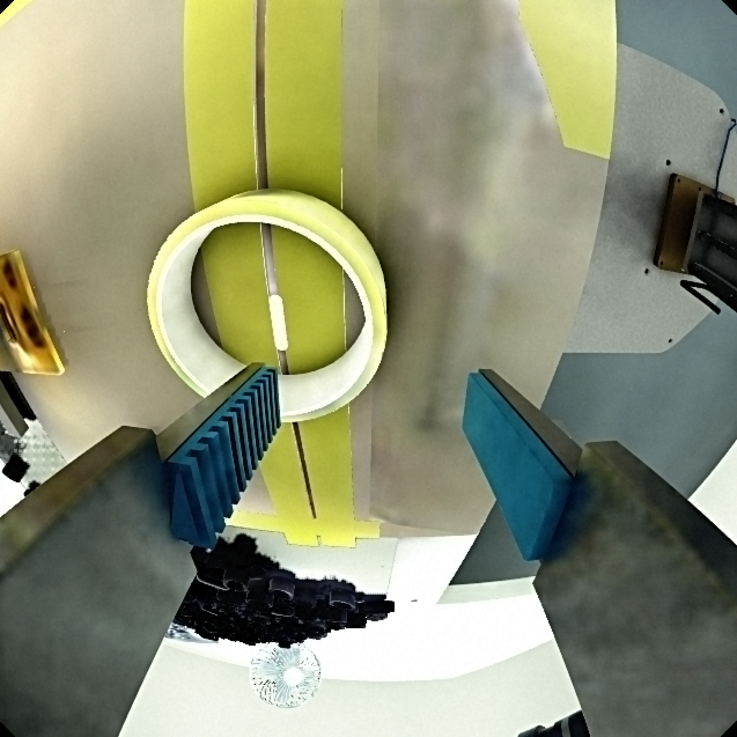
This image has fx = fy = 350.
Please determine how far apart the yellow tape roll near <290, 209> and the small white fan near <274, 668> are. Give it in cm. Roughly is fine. 88 cm
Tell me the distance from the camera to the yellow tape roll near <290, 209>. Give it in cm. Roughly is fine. 9 cm
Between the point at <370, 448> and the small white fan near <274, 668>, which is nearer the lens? The point at <370, 448>
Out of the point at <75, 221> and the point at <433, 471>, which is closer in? The point at <75, 221>
